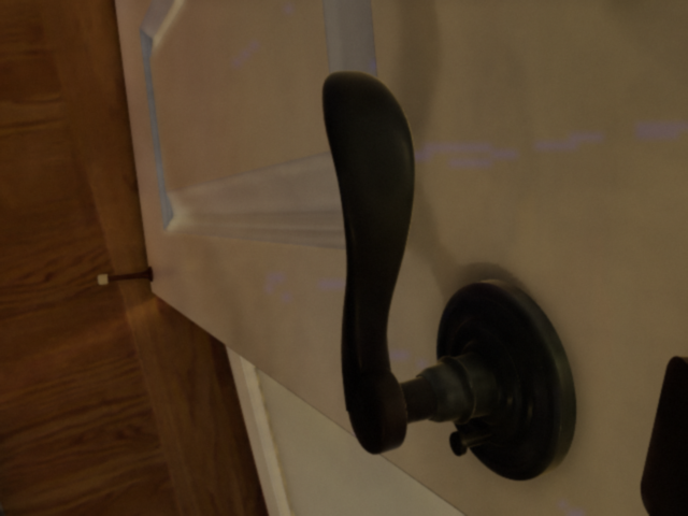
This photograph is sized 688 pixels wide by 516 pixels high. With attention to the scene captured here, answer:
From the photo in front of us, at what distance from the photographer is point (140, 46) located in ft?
2.73

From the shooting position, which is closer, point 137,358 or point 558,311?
point 558,311

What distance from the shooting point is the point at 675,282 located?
0.15 m

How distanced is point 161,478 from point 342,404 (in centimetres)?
83.0

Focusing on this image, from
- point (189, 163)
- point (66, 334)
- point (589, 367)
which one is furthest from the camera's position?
point (66, 334)

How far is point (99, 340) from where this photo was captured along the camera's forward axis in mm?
1030

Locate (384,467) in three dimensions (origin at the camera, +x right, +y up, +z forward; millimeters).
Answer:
(38, -198, 626)

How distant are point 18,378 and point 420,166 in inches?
36.30

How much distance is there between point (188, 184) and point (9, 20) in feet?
1.70

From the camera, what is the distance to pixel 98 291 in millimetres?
1026

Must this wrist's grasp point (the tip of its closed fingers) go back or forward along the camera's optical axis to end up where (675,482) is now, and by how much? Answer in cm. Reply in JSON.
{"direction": "back", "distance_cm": 1.8}

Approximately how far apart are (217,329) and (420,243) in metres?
0.40

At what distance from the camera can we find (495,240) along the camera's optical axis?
0.708 ft

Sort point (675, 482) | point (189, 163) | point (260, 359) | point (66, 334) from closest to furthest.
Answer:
point (675, 482) → point (260, 359) → point (189, 163) → point (66, 334)

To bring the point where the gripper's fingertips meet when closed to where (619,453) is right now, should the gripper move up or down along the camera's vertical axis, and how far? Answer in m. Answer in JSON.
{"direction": "down", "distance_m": 0.037}

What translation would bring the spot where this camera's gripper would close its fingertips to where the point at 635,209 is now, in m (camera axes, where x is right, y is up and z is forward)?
(0.079, 0.028, 0.072)

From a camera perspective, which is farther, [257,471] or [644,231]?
[257,471]

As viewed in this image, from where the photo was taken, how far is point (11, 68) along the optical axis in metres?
0.96

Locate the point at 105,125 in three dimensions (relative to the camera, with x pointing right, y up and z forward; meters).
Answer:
(-0.367, 0.205, 1.018)

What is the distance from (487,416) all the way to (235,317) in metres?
0.36

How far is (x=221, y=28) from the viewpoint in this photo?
479 millimetres

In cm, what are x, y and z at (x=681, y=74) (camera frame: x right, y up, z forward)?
(7.5, 4.1, 14.7)

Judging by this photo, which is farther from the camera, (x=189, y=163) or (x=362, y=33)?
(x=189, y=163)

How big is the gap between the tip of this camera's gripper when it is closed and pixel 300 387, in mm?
337

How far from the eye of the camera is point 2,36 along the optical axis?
95.5 cm

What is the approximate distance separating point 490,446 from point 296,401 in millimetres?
645

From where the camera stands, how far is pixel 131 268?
41.11 inches
